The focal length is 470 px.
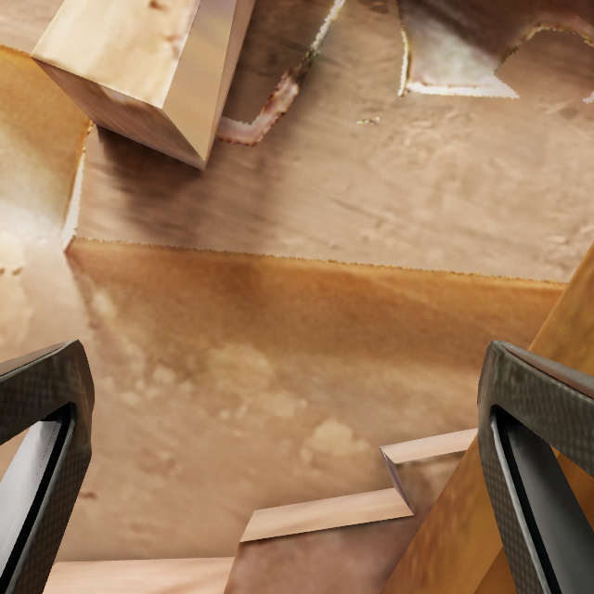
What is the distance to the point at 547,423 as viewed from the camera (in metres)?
0.065

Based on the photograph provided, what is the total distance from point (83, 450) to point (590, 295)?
12.5cm

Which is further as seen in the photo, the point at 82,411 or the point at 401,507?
the point at 401,507

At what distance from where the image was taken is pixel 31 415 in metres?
0.070

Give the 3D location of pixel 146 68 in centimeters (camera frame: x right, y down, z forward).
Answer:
(-5.7, -8.6, 17.8)

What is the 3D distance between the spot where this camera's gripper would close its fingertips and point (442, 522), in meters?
0.077

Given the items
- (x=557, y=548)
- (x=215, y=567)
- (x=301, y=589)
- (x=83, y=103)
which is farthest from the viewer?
(x=83, y=103)

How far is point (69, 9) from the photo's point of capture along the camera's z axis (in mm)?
186

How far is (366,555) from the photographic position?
5.90 inches

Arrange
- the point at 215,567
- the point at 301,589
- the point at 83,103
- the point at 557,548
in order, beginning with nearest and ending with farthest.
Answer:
the point at 557,548, the point at 301,589, the point at 215,567, the point at 83,103

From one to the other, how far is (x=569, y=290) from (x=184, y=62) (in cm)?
15.5

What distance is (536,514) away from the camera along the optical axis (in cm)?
7.2

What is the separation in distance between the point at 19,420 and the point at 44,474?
1.4cm

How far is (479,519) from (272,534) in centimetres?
7.0

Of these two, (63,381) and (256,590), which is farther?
(256,590)

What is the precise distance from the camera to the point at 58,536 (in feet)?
0.253

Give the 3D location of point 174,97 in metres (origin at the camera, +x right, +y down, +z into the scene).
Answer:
(-0.046, -0.075, 0.178)

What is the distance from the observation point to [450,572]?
4.54 inches

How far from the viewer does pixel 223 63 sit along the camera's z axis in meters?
0.190

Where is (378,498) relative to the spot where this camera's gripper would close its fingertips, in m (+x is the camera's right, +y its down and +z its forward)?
(0.033, 0.061, 0.087)

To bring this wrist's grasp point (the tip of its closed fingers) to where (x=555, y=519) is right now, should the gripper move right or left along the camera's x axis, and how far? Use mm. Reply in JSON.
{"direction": "right", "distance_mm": 42}

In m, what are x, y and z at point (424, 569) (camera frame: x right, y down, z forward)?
(0.034, 0.073, 0.127)

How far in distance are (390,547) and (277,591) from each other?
0.038 metres

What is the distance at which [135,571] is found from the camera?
177 mm

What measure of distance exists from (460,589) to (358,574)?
4.9 cm

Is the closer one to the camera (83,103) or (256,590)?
(256,590)

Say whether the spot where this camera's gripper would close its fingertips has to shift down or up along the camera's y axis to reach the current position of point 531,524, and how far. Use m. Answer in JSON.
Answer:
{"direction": "down", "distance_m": 0.021}
